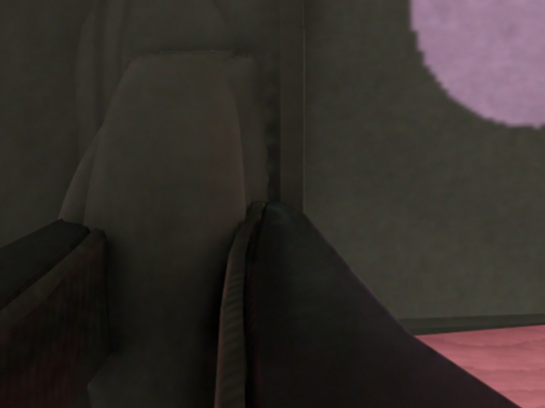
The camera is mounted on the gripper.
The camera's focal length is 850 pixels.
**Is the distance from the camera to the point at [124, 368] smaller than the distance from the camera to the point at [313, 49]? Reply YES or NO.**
YES

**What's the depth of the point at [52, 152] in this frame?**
I'd estimate 9.5 cm.

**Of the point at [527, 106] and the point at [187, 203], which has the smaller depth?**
The point at [187, 203] is nearer the lens.

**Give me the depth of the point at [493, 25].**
Around 14.8 cm.

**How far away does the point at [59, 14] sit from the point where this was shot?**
The camera is 9.3 cm from the point at [59, 14].

